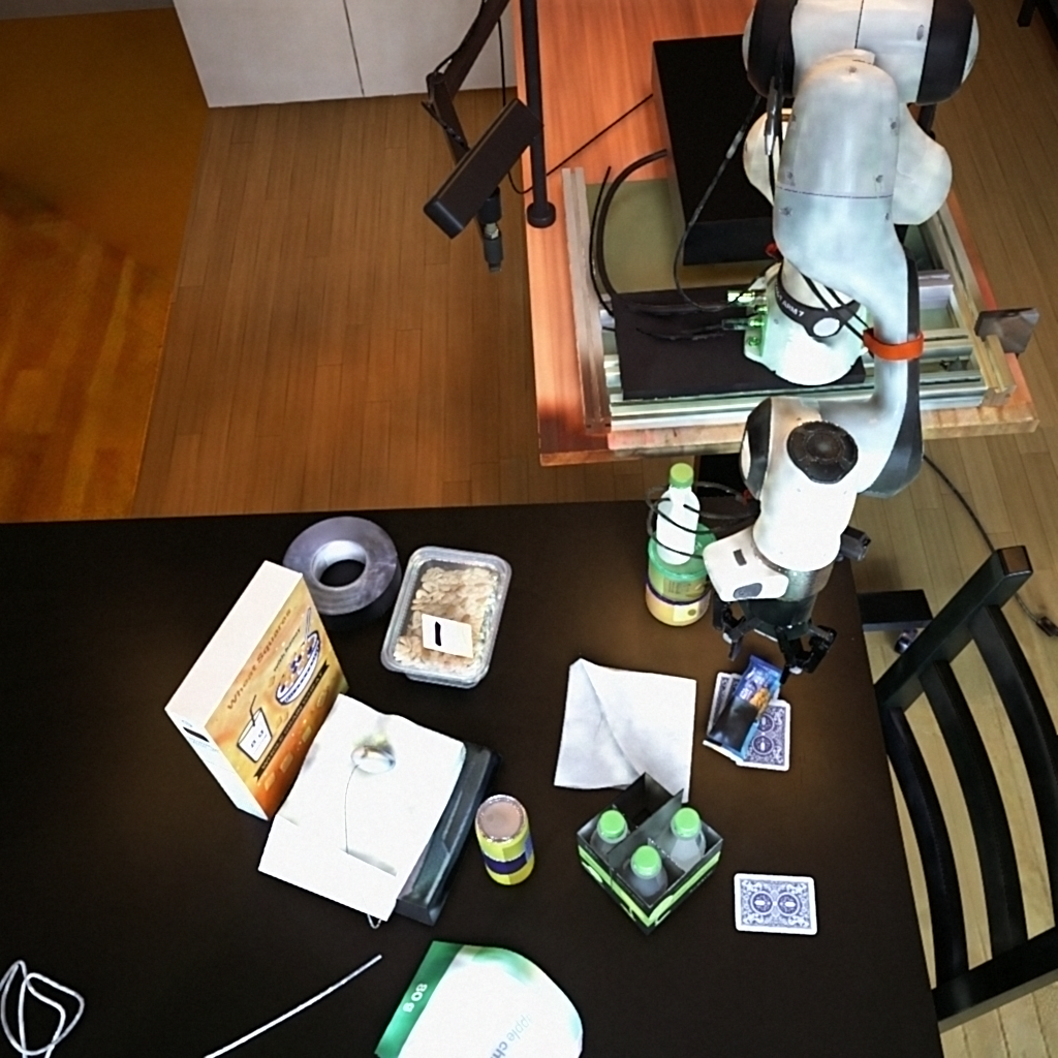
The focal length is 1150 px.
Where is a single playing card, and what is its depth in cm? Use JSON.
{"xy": [768, 896], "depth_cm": 131.6}
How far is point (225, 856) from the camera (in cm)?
138.1
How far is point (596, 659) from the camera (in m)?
1.499
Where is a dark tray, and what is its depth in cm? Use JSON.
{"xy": [417, 889], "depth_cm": 131.2}
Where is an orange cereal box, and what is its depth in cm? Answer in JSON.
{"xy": [272, 682], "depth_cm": 127.9}
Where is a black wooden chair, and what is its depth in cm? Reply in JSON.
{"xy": [1025, 967], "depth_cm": 113.5}
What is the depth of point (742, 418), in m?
1.725
